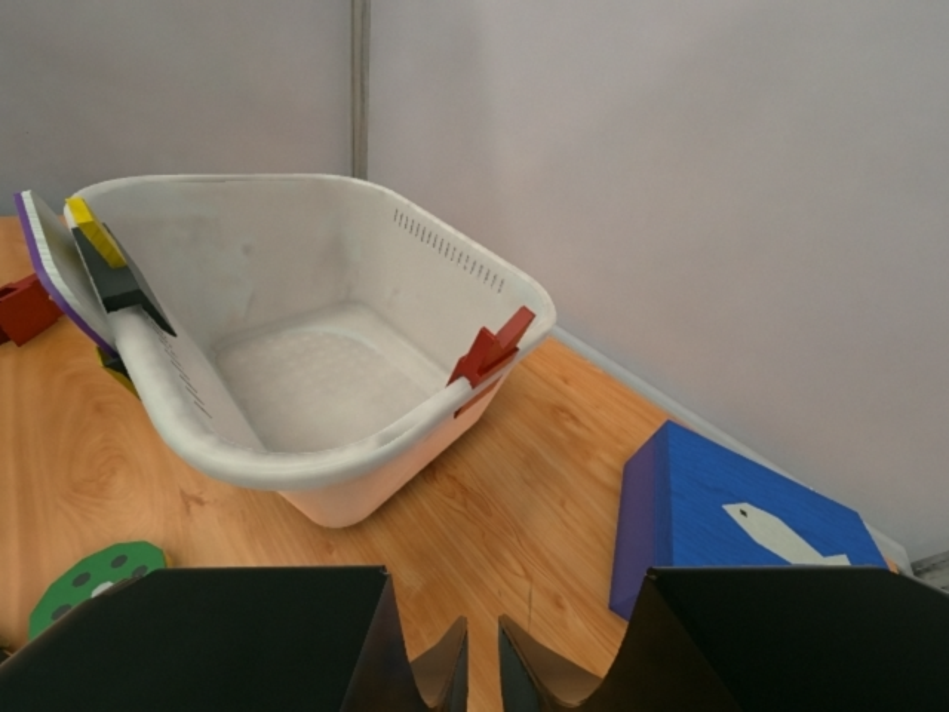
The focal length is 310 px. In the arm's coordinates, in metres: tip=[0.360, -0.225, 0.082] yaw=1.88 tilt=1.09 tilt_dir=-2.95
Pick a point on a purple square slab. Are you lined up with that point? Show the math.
Purple square slab: at (76, 303)
Going straight down, the gripper lands at: (423, 675)
Gap right in the picture: about -0.182 m
Gap up in the picture: about 0.088 m
Picture right, in the arm's axes = (cos(yaw), sin(yaw)) = (cos(1.88), sin(1.88)) = (-0.304, 0.953)
Picture up, in the arm's axes = (-sin(yaw), cos(yaw)) = (-0.953, -0.304)
Move = gap right * picture right + gap up * picture up = -0.182 * (-0.304, 0.953) + 0.088 * (-0.953, -0.304) = (-0.029, -0.200) m
Goal = tip + move = (0.360, -0.225) + (-0.029, -0.200) = (0.331, -0.425) m
Length of the move = sqrt((-0.029)^2 + (-0.200)^2) = 0.202 m
Lined up (within 0.02 m)? 0.202 >= 0.02, so no
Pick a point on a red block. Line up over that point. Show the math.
Red block: at (490, 346)
Going straight down, the gripper lands at: (423, 675)
Gap right in the picture: about -0.004 m
Gap up in the picture: about 0.101 m
Picture right, in the arm's axes = (cos(yaw), sin(yaw)) = (cos(1.88), sin(1.88)) = (-0.304, 0.953)
Picture up, in the arm's axes = (-sin(yaw), cos(yaw)) = (-0.953, -0.304)
Move = gap right * picture right + gap up * picture up = -0.004 * (-0.304, 0.953) + 0.101 * (-0.953, -0.304) = (-0.095, -0.035) m
Goal = tip + move = (0.360, -0.225) + (-0.095, -0.035) = (0.265, -0.260) m
Length of the move = sqrt((-0.095)^2 + (-0.035)^2) = 0.101 m
Lined up before the move (within 0.02 m)? 0.101 >= 0.02, so no
